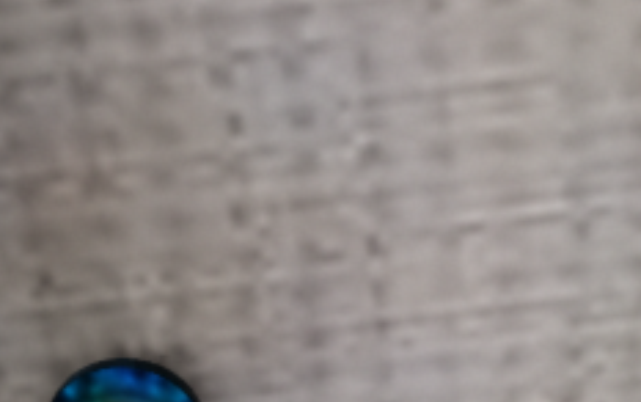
What is the Euclidean distance between pixel (345, 86) and pixel (59, 191) (inches)?
Answer:
About 2.0 inches
Tell me the distance from the viewpoint to pixel (345, 86). I need it in inches.
Answer:
About 7.6 inches
Can you tell how far pixel (620, 340) is from the camera (inches)?
Answer:
About 8.2 inches
